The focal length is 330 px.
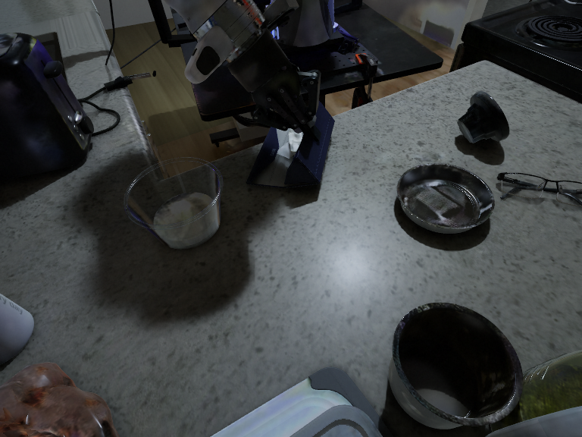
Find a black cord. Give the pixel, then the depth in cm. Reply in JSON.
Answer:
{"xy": [117, 83], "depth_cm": 77.8}

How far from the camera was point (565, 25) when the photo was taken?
0.765 m

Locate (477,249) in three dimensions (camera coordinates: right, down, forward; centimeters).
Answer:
(25.2, 4.3, 45.2)

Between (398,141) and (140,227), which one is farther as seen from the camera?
(398,141)

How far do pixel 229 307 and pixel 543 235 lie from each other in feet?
1.435

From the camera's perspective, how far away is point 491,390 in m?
0.310

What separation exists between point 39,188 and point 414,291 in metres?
0.630

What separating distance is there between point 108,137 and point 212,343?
0.494m

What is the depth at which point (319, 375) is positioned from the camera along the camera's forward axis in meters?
0.353

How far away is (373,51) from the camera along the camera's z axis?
2.828 feet

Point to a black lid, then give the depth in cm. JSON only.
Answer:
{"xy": [474, 127], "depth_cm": 55.7}

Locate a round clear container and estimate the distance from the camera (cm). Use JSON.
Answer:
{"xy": [179, 207], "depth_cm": 50.6}

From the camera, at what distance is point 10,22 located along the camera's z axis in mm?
1124

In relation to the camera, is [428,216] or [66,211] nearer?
[428,216]

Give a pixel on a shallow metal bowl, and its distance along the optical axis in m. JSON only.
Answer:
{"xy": [441, 198], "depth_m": 0.508}

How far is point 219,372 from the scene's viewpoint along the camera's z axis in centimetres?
36.8

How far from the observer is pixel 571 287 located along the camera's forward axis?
410 millimetres

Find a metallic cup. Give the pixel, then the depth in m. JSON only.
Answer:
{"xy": [436, 343], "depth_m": 0.373}

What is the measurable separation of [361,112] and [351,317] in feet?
1.434

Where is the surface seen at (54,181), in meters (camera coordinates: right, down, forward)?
(-0.417, -0.065, 0.588)

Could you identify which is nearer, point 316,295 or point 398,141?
point 316,295

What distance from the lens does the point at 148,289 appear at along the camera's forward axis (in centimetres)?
43.9
